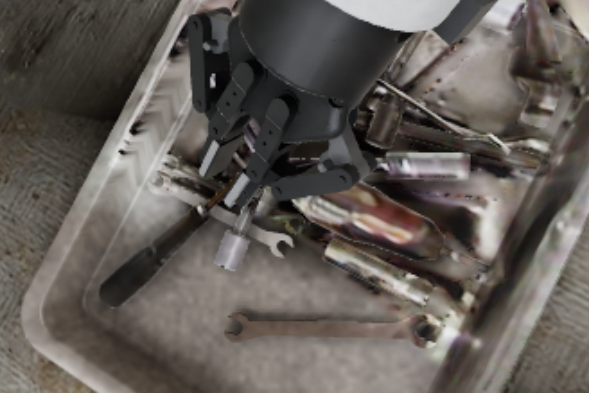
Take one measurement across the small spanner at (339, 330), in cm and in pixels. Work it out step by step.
Physical span ~ 11.5 cm
Opposite edges: (242, 330), (416, 330)
Span in the image = 416 - 242 = 174 px
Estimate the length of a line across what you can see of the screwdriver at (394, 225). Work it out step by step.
Physical span ~ 3.0 cm
Opposite edges: (382, 249), (404, 206)
Span in the image = sqrt((404 - 382)**2 + (249 - 206)**2) = 48 px
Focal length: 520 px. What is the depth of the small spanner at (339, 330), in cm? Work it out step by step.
Distance from the camera = focal length * physical span / span in the image = 520 * 11.5 / 174 = 34.4 cm
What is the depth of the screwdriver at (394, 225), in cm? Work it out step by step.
Distance from the camera = focal length * physical span / span in the image = 520 * 3.0 / 48 = 32.5 cm
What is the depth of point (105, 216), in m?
0.376
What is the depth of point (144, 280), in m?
0.361
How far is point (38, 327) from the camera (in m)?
0.360
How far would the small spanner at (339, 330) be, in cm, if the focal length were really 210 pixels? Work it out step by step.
Distance from the camera = focal length * physical span / span in the image = 210 * 11.5 / 174 = 13.9 cm
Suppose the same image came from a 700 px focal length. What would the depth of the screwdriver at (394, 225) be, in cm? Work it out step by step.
Distance from the camera = focal length * physical span / span in the image = 700 * 3.0 / 48 = 43.8 cm
